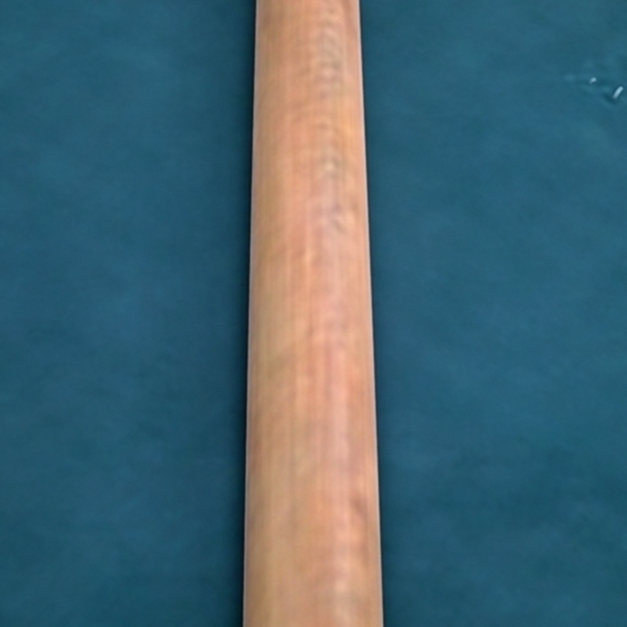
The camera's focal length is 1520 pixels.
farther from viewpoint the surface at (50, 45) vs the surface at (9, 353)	The surface at (50, 45).
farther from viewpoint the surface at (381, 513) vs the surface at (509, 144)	The surface at (509, 144).
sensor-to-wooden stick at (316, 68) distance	343 millimetres.
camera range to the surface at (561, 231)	360 millimetres.
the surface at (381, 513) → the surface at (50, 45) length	146 millimetres.
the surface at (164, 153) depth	354 millimetres.
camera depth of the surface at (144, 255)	334 millimetres.
